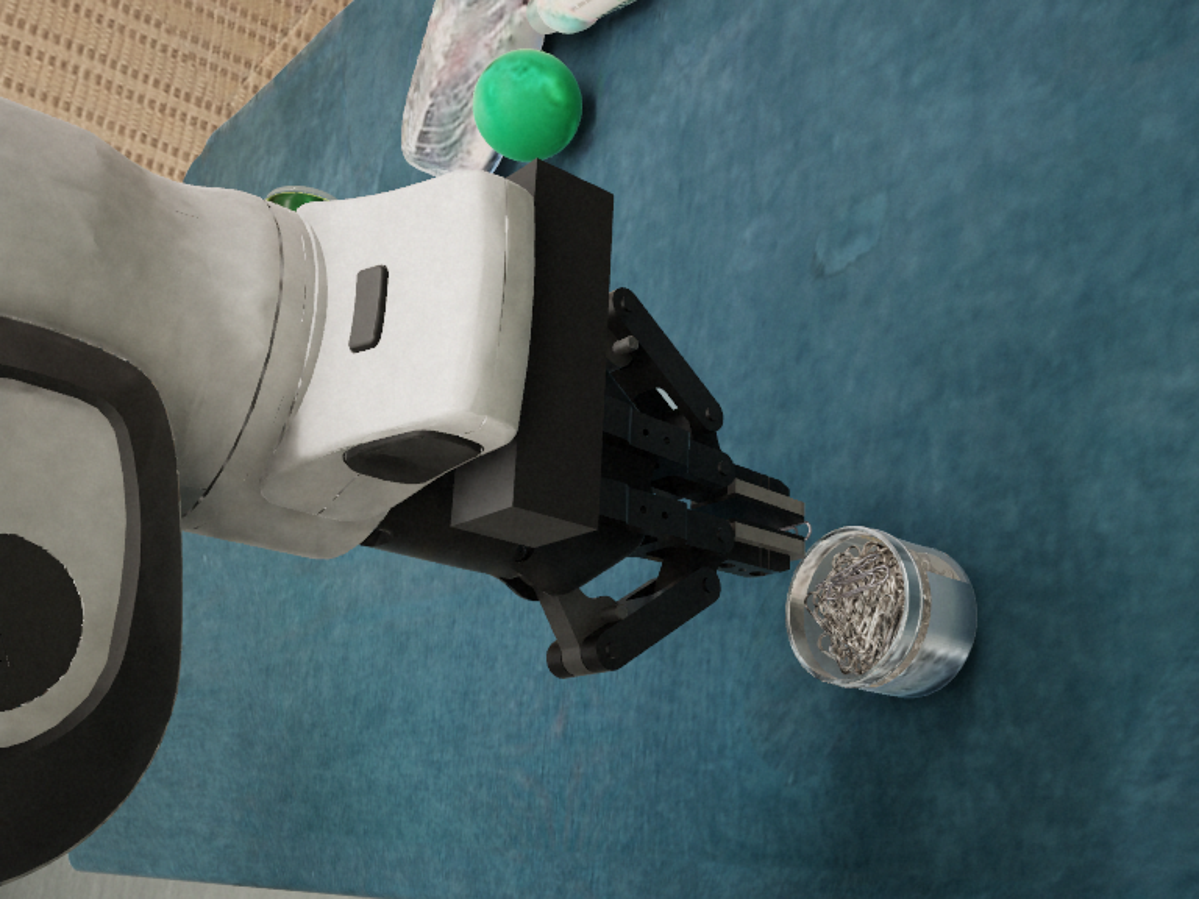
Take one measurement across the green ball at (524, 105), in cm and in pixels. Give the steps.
True span ~ 6.2 cm
Edge pixels: (473, 105), (582, 105)
Span in the image = 582 - 473 = 109 px
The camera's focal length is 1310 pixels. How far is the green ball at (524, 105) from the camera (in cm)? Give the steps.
Distance from the camera = focal length * true span / span in the image = 1310 * 6.2 / 109 = 74.5 cm
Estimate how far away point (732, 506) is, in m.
0.449
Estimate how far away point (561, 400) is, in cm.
30.9
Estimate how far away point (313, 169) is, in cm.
107.7
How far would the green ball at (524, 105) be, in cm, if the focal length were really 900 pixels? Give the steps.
Distance from the camera = focal length * true span / span in the image = 900 * 6.2 / 109 = 51.2 cm
